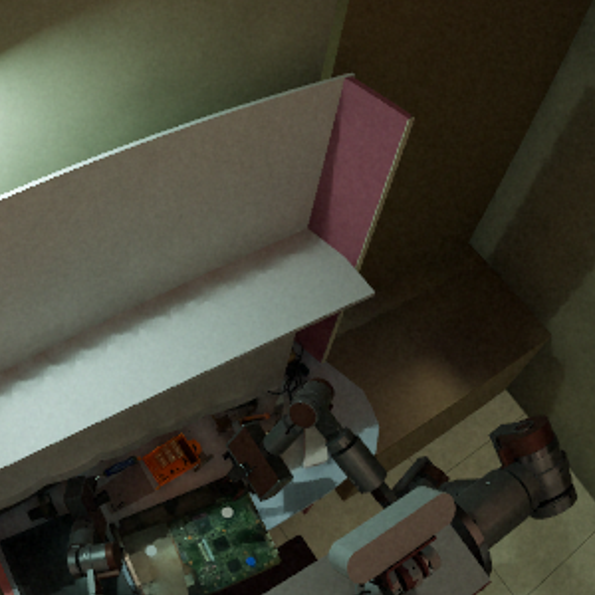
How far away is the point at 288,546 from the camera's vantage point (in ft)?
6.488

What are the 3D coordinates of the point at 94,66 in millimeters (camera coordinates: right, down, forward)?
(-326, -381, 1000)

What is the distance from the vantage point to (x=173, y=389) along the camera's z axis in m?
1.293

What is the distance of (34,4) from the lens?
0.844 meters

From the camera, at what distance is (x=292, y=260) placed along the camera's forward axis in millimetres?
1510

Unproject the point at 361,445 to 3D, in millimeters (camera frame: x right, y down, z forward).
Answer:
(133, 301, 1325)

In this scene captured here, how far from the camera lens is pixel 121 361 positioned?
129.4cm

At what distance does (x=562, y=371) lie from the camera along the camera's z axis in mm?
2488

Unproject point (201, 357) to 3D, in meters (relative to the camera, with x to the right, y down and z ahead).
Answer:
(-0.195, 0.122, 1.328)

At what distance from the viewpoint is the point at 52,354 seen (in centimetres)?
128.0

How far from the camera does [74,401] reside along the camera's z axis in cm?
122.8

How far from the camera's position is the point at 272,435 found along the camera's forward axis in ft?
4.359
